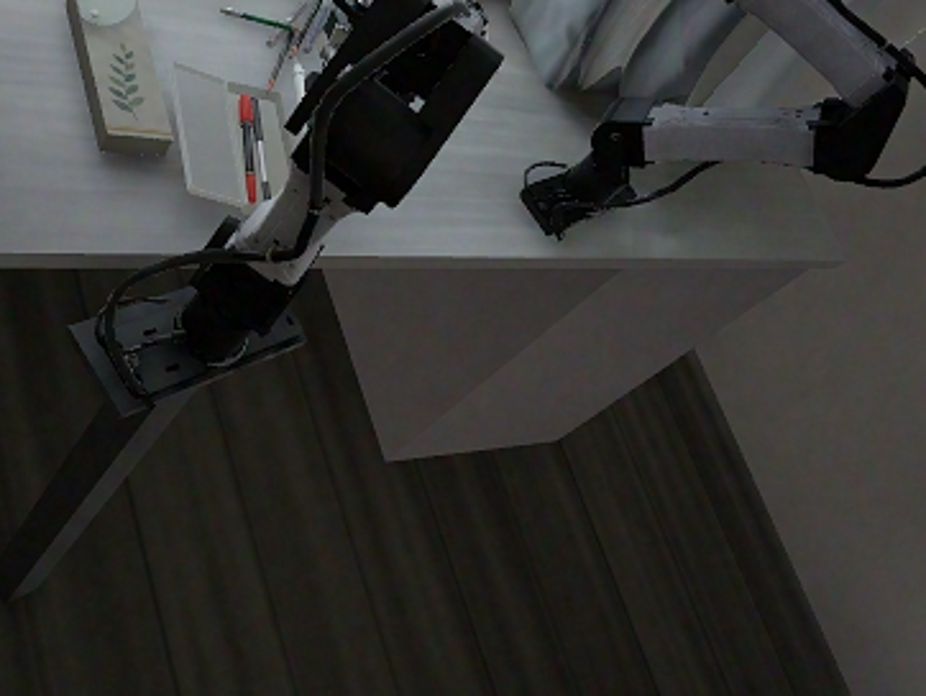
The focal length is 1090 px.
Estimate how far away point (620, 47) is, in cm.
159.4
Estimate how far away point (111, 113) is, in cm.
108.2
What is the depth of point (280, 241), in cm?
85.9
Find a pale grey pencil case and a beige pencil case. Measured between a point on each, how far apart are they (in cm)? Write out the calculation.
Pale grey pencil case: pixel (203, 162), depth: about 112.7 cm
Beige pencil case: pixel (98, 14), depth: about 112.5 cm
Difference in the image plane: about 18.7 cm
Depth difference = 112.7 - 112.5 = 0.2 cm
Total distance = sqrt(difference in the image plane^2 + depth difference^2) = sqrt(18.7^2 + 0.2^2) = 18.7 cm
